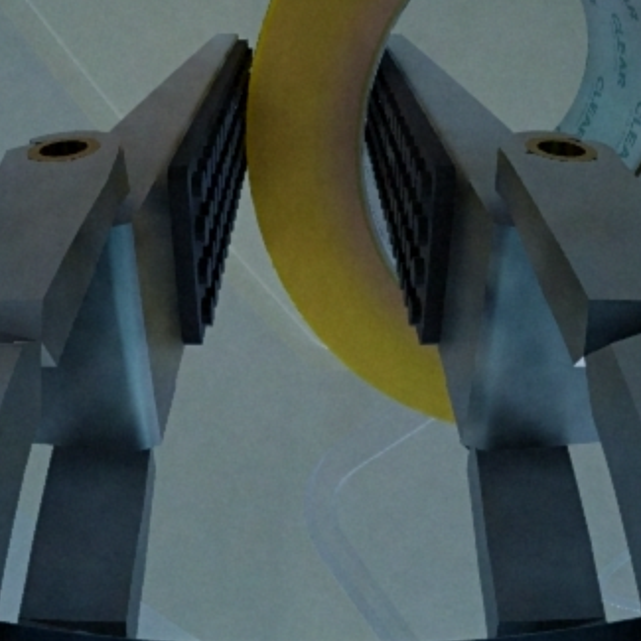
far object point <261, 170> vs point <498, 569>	point <261, 170>
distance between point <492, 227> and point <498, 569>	1in
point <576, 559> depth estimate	2in
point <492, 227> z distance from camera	2in
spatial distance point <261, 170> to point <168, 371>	2in
